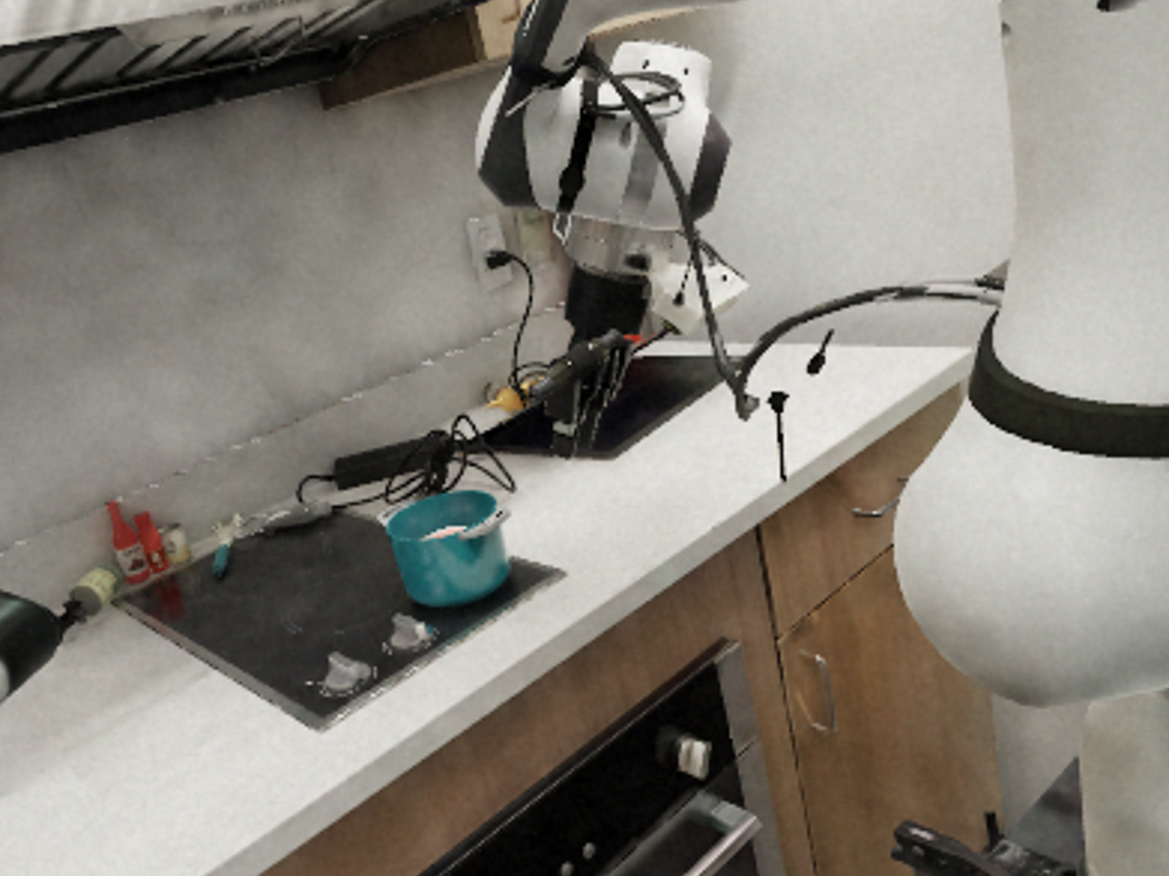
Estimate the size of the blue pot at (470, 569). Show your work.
Actual size ≈ 10.6 cm
Edge pixels: (398, 559), (504, 539)
Size in pixels = sqrt((504 - 398)^2 + (559 - 539)^2) = 108 px
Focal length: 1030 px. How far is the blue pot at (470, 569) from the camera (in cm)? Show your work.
Depth = focal length * actual size / size in pixels = 1030 * 10.6 / 108 = 101.1 cm
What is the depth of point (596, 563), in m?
1.034
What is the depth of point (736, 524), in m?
1.070
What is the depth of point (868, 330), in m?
1.521
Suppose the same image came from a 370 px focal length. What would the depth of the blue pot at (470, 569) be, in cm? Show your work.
Depth = focal length * actual size / size in pixels = 370 * 10.6 / 108 = 36.3 cm
